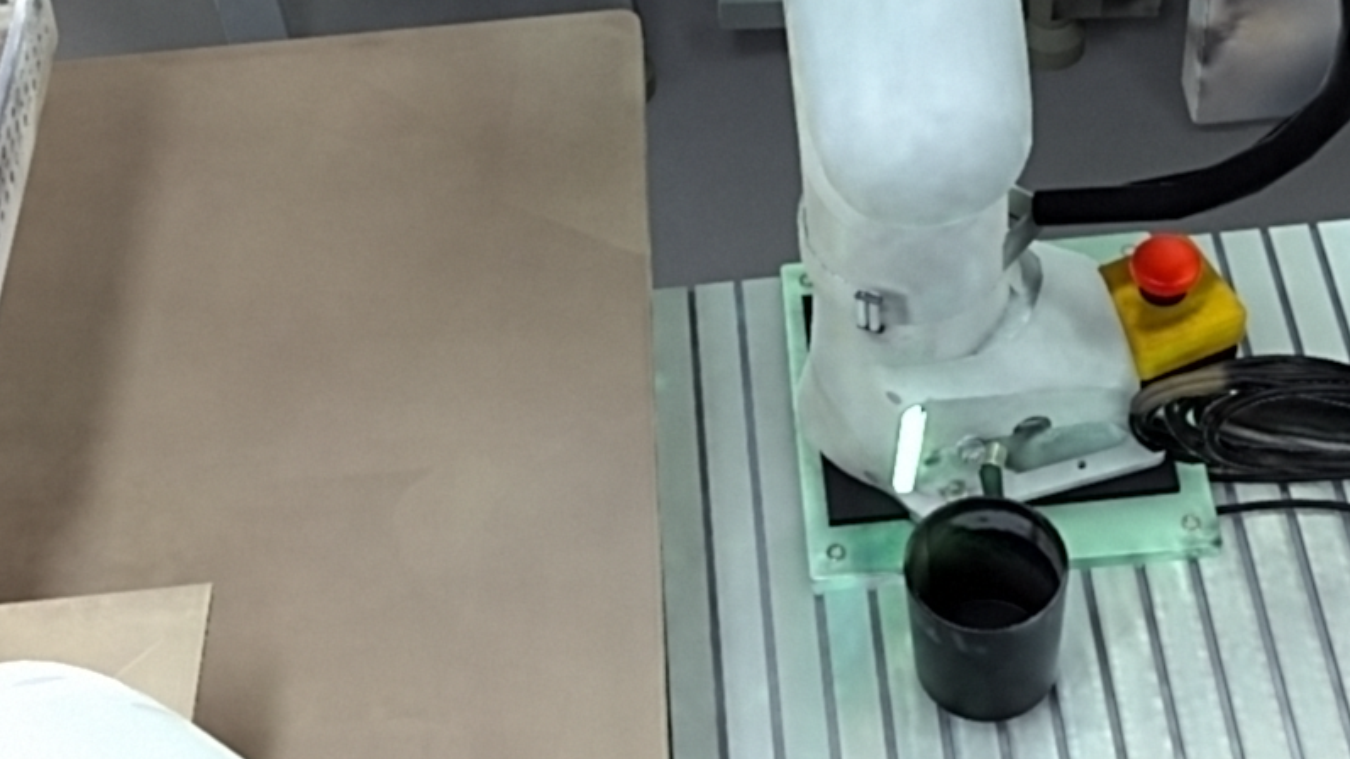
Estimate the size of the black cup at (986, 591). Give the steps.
Actual size ≈ 12.7 cm
Opposite edges: (986, 495), (986, 722)
Size in pixels = 722 - 495 = 227 px
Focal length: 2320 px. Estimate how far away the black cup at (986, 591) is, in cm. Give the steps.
Depth = focal length * actual size / size in pixels = 2320 * 12.7 / 227 = 129.8 cm
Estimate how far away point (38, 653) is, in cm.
107.7
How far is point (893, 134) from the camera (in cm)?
105.9
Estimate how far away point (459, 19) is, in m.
2.800
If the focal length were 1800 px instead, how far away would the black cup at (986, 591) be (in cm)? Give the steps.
Depth = focal length * actual size / size in pixels = 1800 * 12.7 / 227 = 100.7 cm
